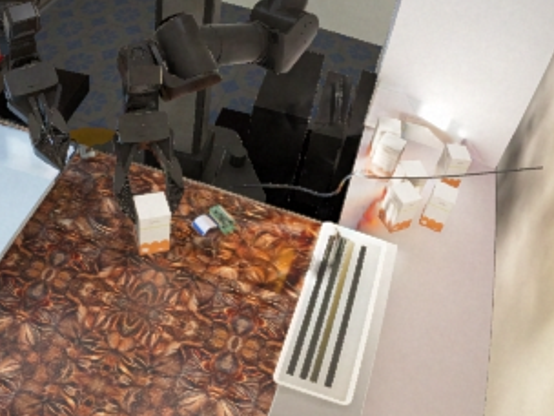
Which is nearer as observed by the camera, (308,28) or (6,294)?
(6,294)

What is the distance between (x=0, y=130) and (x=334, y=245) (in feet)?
2.137

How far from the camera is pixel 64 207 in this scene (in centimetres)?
103.6

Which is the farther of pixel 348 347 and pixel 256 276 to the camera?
pixel 256 276

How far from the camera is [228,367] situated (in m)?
0.881

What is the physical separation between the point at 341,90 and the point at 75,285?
1.447m

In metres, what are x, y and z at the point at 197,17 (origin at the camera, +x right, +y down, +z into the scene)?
(-0.187, -0.459, 1.378)

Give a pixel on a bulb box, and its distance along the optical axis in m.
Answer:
(434, 216), 1.181 m

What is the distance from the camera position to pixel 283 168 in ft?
6.786

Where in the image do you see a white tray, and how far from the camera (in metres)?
(363, 296), 1.010 metres

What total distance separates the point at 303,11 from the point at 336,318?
0.567 metres

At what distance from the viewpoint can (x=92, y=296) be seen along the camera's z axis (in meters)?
0.922

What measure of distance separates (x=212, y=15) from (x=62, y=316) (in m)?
0.823

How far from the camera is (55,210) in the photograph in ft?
3.369

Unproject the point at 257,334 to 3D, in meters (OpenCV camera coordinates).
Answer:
(-0.029, 0.200, 0.929)

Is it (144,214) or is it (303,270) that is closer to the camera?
(144,214)

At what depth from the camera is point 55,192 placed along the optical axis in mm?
1056

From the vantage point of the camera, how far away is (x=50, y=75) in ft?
2.804

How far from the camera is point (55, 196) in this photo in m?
1.050
